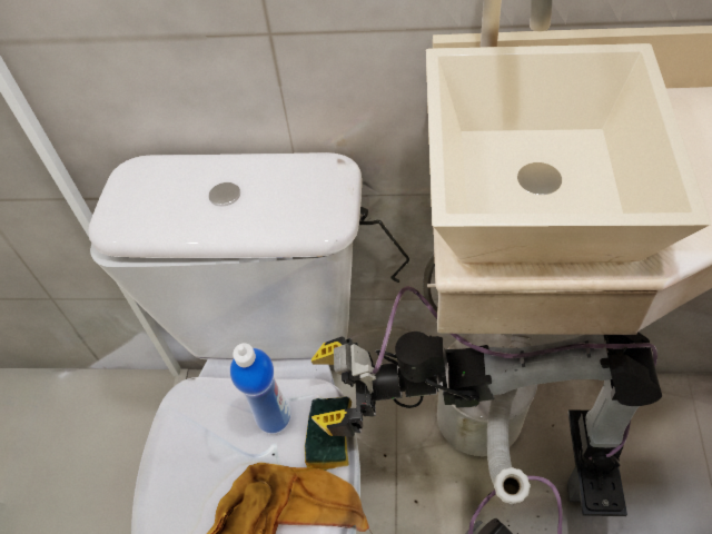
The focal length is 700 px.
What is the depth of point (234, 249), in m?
1.002
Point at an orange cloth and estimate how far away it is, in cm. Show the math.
Location: (253, 505)
Endpoints: (220, 498), (360, 498)
Span in the image = 360 − 220 = 140 px
True span ≈ 22.4 cm
Depth = focal length × true span ÷ span in the image = 700 × 22.4 ÷ 140 = 112.0 cm
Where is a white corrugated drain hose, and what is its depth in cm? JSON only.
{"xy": [497, 433], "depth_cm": 117.6}
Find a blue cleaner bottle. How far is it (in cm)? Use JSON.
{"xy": [260, 395], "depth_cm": 106.9}
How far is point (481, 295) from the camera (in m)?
0.827
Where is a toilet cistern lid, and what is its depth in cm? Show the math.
Location: (176, 221)
Endpoints: (95, 208), (360, 204)
Span in the image = √((360 − 95)² + (208 − 204)²) = 265 px
True span ≈ 40.2 cm
Depth = focal length × true span ÷ span in the image = 700 × 40.2 ÷ 265 = 106.2 cm
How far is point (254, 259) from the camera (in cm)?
102.3
